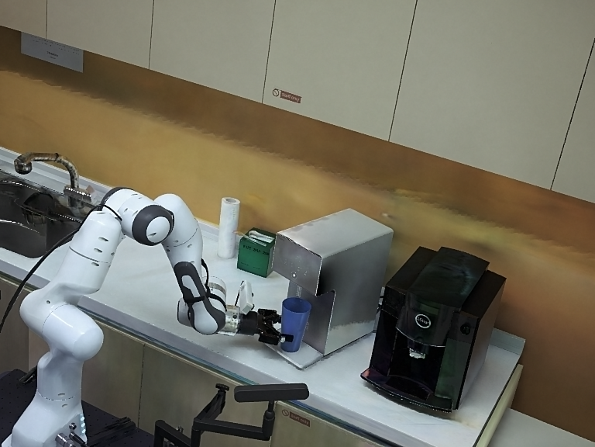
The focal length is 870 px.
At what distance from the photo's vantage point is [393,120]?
2405mm

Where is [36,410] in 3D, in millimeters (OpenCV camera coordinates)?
(-662, 475, 2198)

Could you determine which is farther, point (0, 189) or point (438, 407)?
point (0, 189)

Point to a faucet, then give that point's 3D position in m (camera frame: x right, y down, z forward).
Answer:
[22,161], at (-0.962, -0.218, 3.021)

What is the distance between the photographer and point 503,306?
2.782 m

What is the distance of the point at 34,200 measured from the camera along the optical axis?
3.317 metres

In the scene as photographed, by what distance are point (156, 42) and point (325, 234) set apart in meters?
0.802

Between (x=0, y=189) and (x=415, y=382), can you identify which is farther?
(x=0, y=189)

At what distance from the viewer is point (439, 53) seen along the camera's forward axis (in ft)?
7.460

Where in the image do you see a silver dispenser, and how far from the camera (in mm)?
(317, 254), 2382 mm

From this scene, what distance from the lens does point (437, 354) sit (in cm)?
243.2

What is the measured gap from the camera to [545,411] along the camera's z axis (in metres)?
2.842

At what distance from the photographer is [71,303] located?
2.163 metres

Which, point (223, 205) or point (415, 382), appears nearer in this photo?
point (415, 382)

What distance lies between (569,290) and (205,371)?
114.1 centimetres

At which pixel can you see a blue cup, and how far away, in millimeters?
(295,313), 2501 millimeters

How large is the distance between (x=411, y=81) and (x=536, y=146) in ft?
1.224

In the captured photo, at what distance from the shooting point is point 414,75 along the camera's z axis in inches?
91.56

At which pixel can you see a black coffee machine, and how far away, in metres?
(407, 361), 2.494 metres

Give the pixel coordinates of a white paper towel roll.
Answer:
(228, 225)

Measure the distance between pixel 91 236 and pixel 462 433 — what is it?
113.9 cm

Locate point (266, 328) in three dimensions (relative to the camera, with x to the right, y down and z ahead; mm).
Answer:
(-92, 307, 2527)
